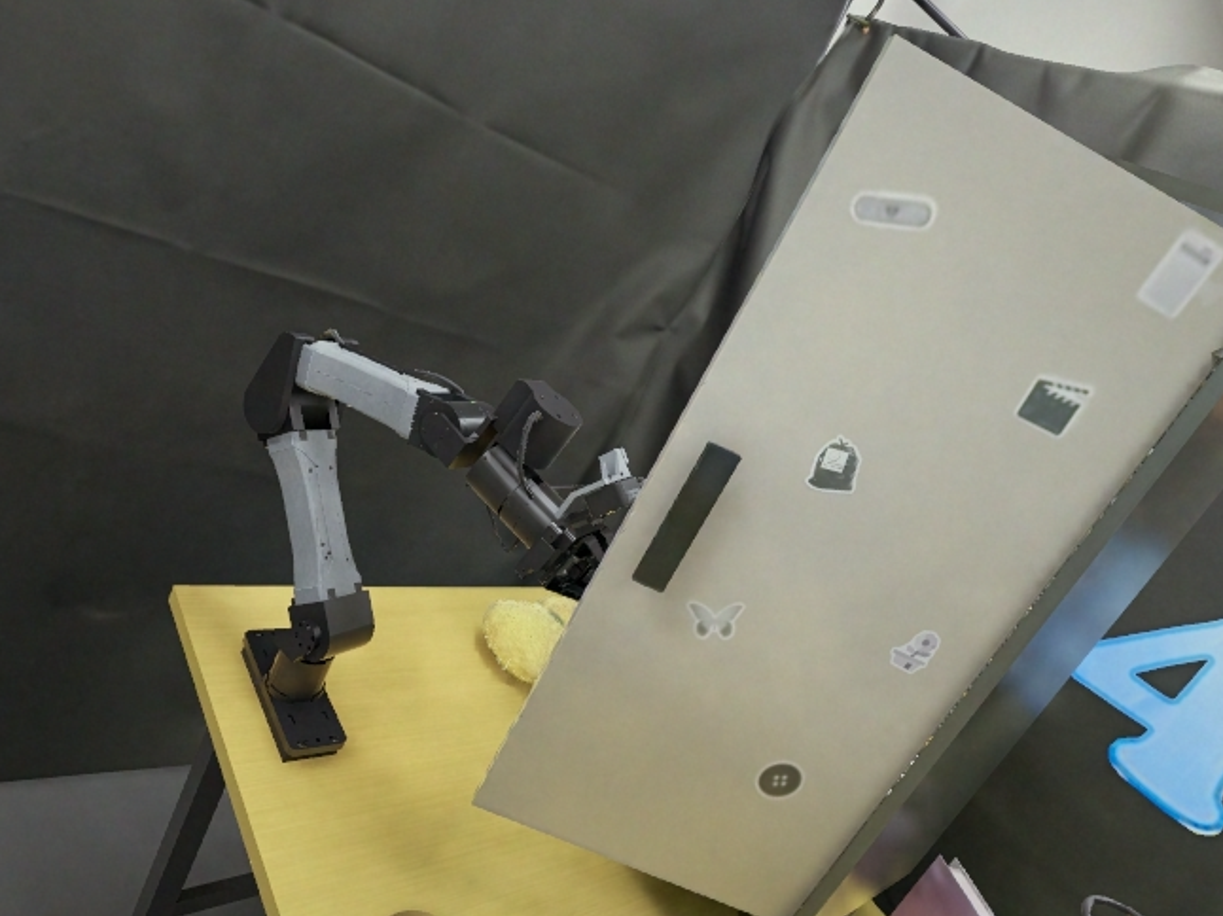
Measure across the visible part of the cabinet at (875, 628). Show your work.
Actual span ≈ 77.2 cm
Endpoints: (725, 903), (1131, 163)
Apparent span = √((1131 − 725)² + (903 − 163)²) = 844 px
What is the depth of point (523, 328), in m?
1.643
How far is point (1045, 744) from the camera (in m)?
1.215
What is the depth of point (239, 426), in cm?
141.4
